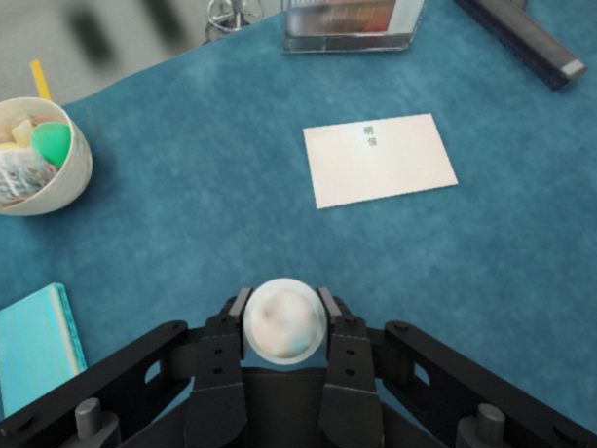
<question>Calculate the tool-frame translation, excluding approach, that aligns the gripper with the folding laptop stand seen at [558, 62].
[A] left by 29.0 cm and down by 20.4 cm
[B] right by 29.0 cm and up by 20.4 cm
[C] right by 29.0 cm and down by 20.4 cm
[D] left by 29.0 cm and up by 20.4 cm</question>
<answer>[B] right by 29.0 cm and up by 20.4 cm</answer>
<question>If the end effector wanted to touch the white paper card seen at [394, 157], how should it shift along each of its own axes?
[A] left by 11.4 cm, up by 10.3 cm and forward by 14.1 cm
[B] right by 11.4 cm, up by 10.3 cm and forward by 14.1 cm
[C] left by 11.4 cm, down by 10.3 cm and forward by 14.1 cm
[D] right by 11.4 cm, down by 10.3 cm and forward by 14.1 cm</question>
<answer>[B] right by 11.4 cm, up by 10.3 cm and forward by 14.1 cm</answer>
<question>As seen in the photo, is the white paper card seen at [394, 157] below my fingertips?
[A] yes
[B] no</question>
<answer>[B] no</answer>
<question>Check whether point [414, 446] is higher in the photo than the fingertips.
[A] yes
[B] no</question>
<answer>[B] no</answer>
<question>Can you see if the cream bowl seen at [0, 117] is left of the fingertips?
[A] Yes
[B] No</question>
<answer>[A] Yes</answer>
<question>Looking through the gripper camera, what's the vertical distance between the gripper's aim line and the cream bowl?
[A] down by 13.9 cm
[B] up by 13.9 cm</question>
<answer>[B] up by 13.9 cm</answer>
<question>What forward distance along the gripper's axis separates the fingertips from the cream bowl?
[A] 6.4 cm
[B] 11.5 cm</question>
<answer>[B] 11.5 cm</answer>
